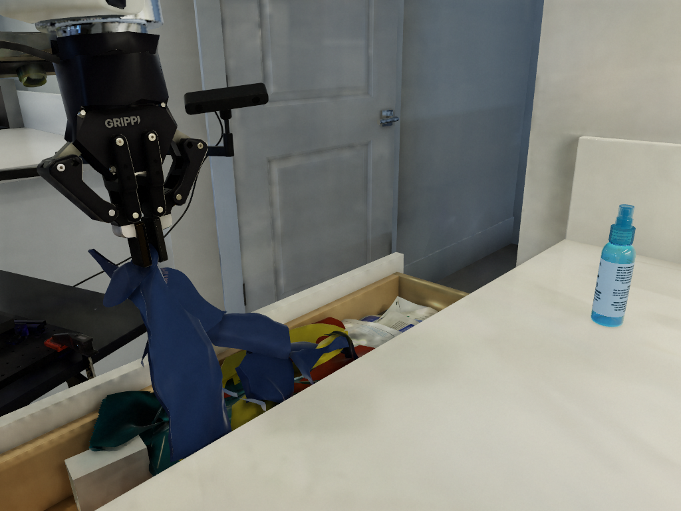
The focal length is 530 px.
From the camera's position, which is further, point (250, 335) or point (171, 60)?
point (171, 60)

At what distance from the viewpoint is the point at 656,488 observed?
0.346m

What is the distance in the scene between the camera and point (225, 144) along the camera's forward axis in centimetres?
118.4

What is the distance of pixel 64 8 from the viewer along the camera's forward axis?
31.7 cm

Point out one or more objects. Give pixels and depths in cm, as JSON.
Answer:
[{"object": "dark blue sheet", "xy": [155, 297], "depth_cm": 44.7}, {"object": "blue bottle", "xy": [606, 288], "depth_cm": 53.8}]

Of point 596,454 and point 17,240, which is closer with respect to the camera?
point 596,454

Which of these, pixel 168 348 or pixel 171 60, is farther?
pixel 171 60

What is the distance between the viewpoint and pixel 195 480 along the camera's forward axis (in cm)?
35.8

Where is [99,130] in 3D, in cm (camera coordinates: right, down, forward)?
(-17.8, -9.2, 39.3)

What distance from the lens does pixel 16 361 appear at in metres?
0.829

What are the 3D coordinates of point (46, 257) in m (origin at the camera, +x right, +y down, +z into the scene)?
(-0.869, 0.007, 1.577)

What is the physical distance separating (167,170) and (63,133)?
2.122 ft

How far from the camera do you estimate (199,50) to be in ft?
5.397

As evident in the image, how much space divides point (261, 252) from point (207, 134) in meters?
0.498

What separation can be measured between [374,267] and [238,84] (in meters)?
1.090

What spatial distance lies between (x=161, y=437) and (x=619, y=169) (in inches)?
26.79

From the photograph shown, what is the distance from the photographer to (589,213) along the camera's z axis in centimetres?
77.7

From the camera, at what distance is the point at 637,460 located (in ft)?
1.212
